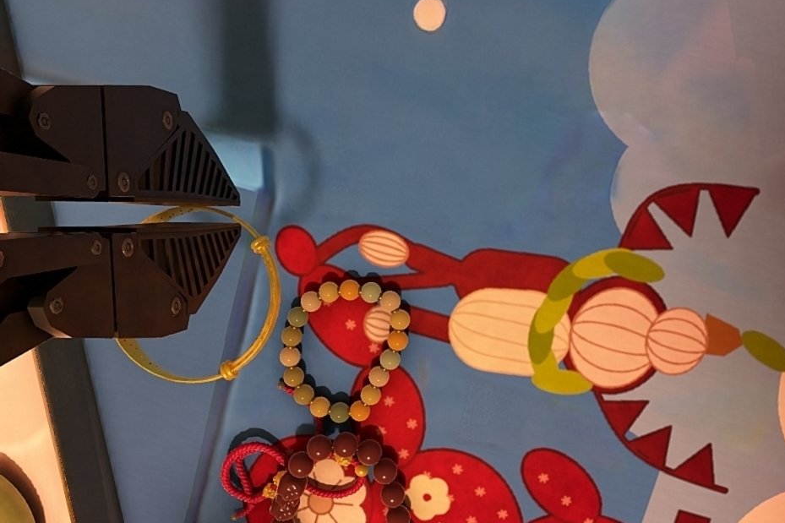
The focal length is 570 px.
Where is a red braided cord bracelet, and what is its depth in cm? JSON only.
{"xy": [271, 492], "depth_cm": 26.5}
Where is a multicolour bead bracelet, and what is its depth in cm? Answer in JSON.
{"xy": [382, 378], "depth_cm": 25.3}
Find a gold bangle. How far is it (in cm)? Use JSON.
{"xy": [137, 356], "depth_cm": 19.6}
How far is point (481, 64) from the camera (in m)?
0.24
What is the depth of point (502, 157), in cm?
24.6
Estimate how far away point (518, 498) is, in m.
0.26
